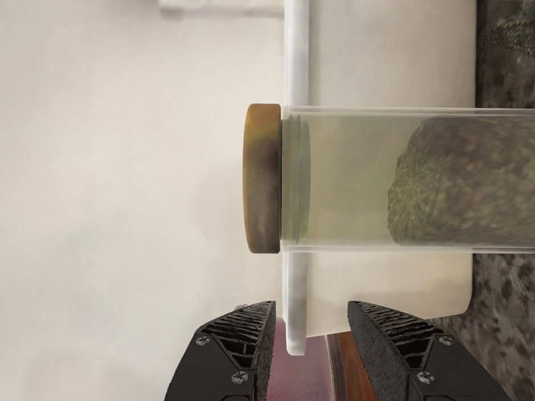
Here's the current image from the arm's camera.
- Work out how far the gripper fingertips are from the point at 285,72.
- Around 13.6 centimetres
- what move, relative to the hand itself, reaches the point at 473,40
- 9.8 centimetres right, 15.0 centimetres up and 4.0 centimetres forward
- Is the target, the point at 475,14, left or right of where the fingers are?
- Right
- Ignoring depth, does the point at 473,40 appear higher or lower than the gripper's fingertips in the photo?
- Higher
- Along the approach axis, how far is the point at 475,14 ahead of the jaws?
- Around 4.4 centimetres
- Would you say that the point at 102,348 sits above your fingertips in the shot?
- No
